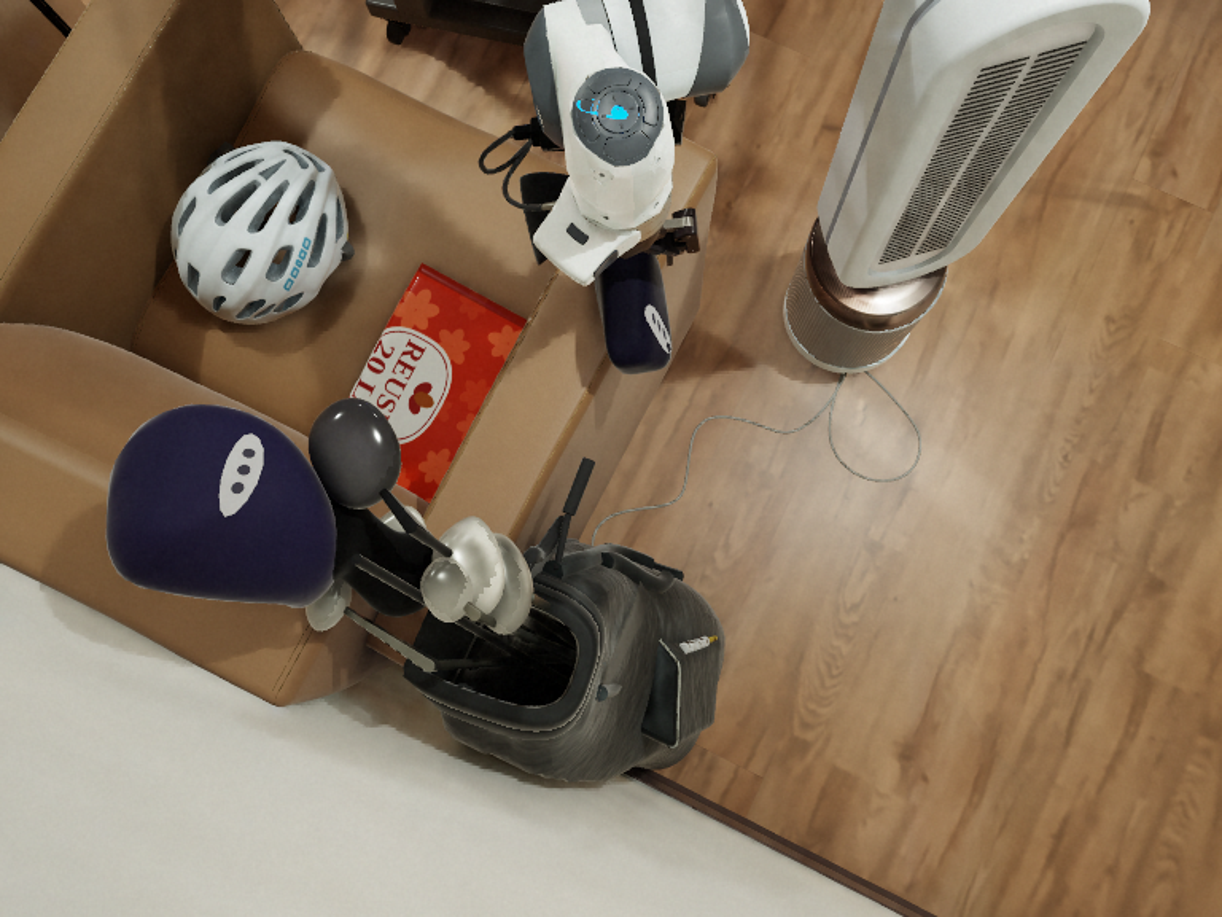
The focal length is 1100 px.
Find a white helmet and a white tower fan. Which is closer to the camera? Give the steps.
White helmet: at (252, 169), depth: about 138.5 cm
White tower fan: at (925, 97), depth: about 101.6 cm
Depths: 101.6 < 138.5
Closer: white tower fan
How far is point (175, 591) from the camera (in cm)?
85.3
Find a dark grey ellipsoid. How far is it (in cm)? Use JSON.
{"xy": [369, 462], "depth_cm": 90.6}
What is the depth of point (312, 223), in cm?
139.3
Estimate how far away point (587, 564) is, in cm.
124.2
